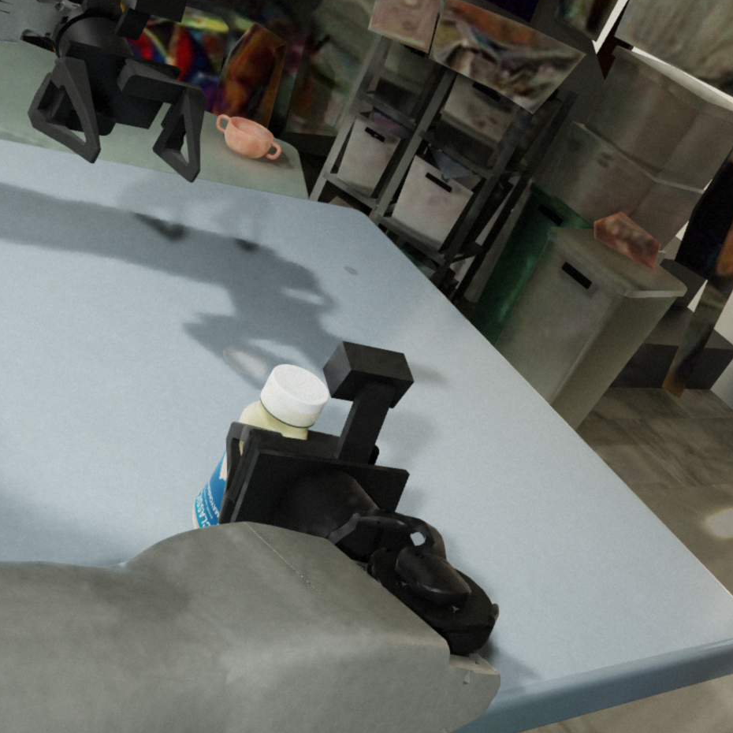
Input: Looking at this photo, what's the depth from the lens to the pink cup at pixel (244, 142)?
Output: Close to 2.180 m.
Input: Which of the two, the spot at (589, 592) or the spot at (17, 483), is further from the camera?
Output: The spot at (589, 592) is deeper.
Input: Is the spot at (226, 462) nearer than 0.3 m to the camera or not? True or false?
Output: false
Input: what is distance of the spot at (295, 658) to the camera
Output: Roughly 0.368 m from the viewpoint.
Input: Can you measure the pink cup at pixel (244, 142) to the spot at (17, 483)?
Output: About 1.602 m apart.
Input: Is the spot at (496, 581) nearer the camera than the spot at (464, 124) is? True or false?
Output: true
